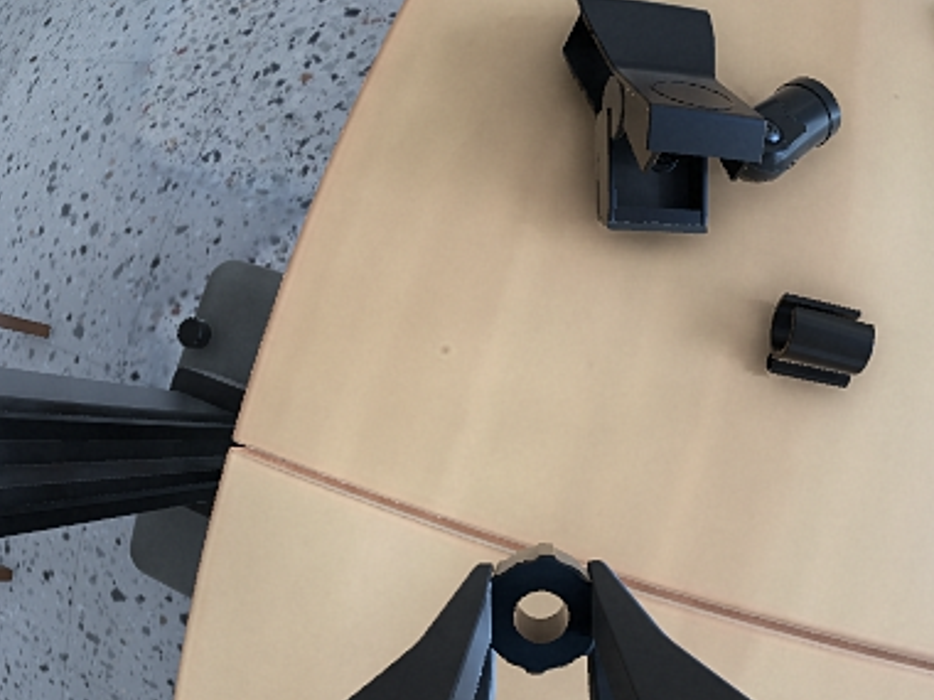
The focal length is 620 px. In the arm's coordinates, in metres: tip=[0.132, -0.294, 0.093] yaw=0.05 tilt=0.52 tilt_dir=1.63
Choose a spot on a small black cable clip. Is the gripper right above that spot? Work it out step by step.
Small black cable clip: at (831, 337)
Where the gripper would land: (539, 540)
Gap right in the image ≈ 0.080 m
Gap up in the image ≈ 0.053 m
Image right, in the arm's axes = (cos(yaw), sin(yaw)) = (cos(0.05), sin(0.05)) = (0.999, 0.050)
Image up, in the arm's axes = (-sin(yaw), cos(yaw)) = (-0.050, 0.999)
Move = gap right × image right + gap up × image up = 0.080 × (0.999, 0.050) + 0.053 × (-0.050, 0.999) = (0.077, 0.057) m
Goal = tip + move = (0.132, -0.294) + (0.077, 0.057) = (0.209, -0.237) m
Distance to move = √(0.077² + 0.057²) = 0.096 m
Lined up (within 0.02 m)? 0.096 ≥ 0.02, so no
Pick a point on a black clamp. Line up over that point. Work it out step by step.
Black clamp: at (659, 175)
Where the gripper would land: (539, 540)
Gap right in the image ≈ 0.037 m
Gap up in the image ≈ 0.101 m
Image right, in the arm's axes = (cos(yaw), sin(yaw)) = (cos(0.05), sin(0.05)) = (0.999, 0.050)
Image up, in the arm's axes = (-sin(yaw), cos(yaw)) = (-0.050, 0.999)
Move = gap right × image right + gap up × image up = 0.037 × (0.999, 0.050) + 0.101 × (-0.050, 0.999) = (0.032, 0.103) m
Goal = tip + move = (0.132, -0.294) + (0.032, 0.103) = (0.164, -0.191) m
Distance to move = √(0.032² + 0.103²) = 0.108 m
Lined up before moving (within 0.02 m)? 0.108 ≥ 0.02, so no
